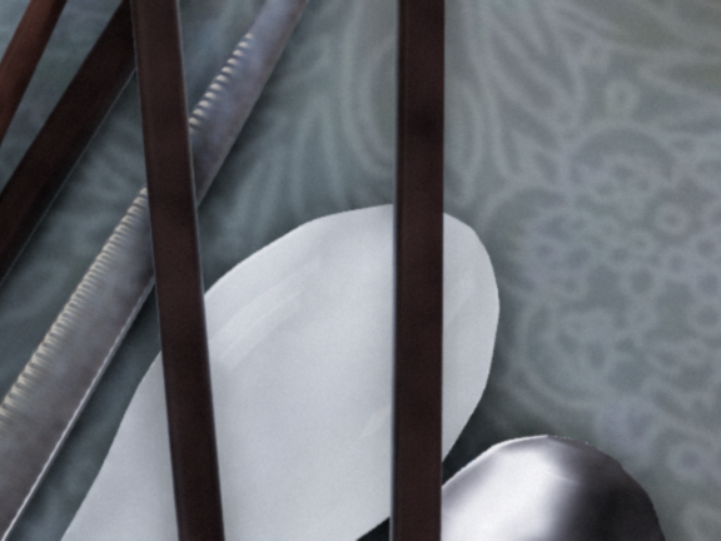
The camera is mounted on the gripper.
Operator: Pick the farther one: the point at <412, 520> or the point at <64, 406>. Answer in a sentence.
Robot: Comparing how far the point at <412, 520> and the point at <64, 406> are from the camera, the farther is the point at <64, 406>.
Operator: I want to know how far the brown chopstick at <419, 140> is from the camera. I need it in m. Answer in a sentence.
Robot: The camera depth at the brown chopstick at <419, 140> is 0.119 meters.
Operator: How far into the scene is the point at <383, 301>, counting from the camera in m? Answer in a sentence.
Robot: The distance between the lens and the point at <383, 301> is 0.132 meters.
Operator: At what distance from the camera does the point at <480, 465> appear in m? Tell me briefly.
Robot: The camera depth at the point at <480, 465> is 0.118 meters.
